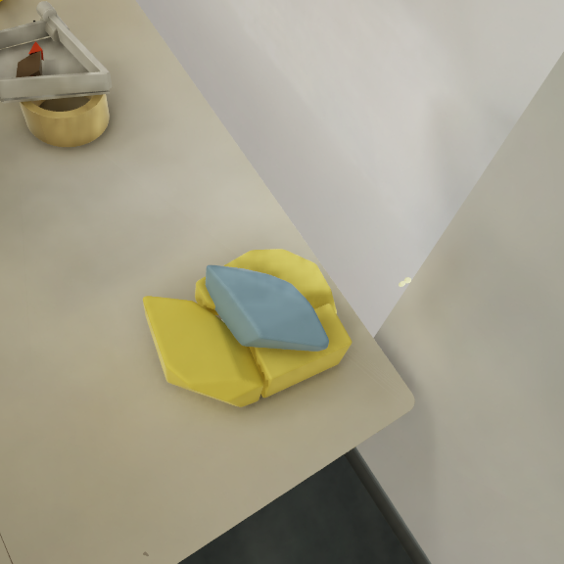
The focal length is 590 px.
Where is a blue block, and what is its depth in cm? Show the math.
Pixel: (266, 317)
Edges: (263, 347), (270, 275)
Size in the image = sqrt((270 - 263)^2 + (347 - 275)^2) = 72 px
Physical size: about 6.7 cm
Distance = focal length * physical size / size in the image = 590 * 6.7 / 72 = 54.9 cm
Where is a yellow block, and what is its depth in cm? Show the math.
Pixel: (190, 357)
Edges: (187, 389), (213, 313)
Size in the image = sqrt((213 - 187)^2 + (389 - 313)^2) = 80 px
Physical size: about 7.5 cm
Distance = focal length * physical size / size in the image = 590 * 7.5 / 80 = 55.3 cm
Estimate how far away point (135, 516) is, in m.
0.532
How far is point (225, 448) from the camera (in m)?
0.573
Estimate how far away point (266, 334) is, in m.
0.507
